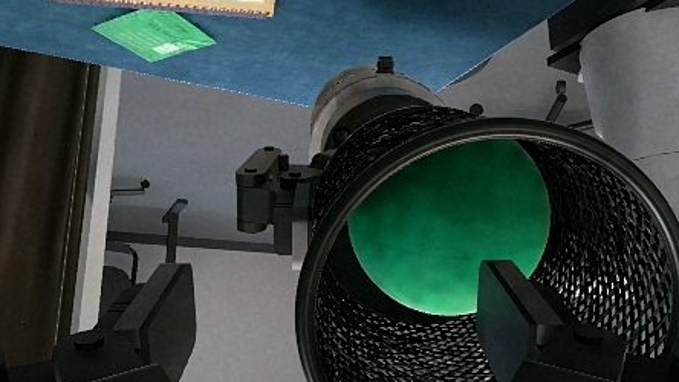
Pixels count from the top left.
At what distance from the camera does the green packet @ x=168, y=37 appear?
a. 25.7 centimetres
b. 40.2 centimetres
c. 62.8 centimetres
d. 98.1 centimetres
c

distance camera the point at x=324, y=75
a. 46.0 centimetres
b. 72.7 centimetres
b

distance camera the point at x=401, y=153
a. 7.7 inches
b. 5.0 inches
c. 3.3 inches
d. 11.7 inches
b

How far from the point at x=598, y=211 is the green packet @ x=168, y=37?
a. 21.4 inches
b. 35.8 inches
a

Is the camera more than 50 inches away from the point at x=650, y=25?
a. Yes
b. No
b

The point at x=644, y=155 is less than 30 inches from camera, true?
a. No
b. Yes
b

